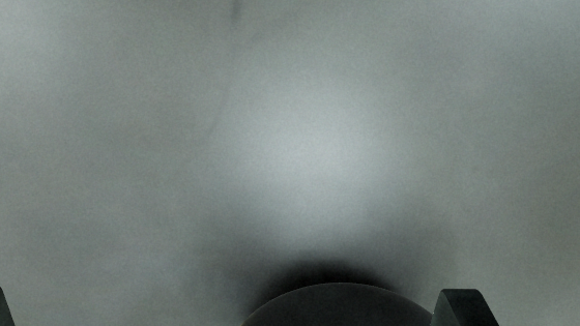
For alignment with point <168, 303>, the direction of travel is left.
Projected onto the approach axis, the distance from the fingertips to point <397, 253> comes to 13.6 centimetres.
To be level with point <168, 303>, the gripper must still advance 13.6 centimetres.
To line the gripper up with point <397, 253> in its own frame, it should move 9.8 centimetres right and 13.3 centimetres down.
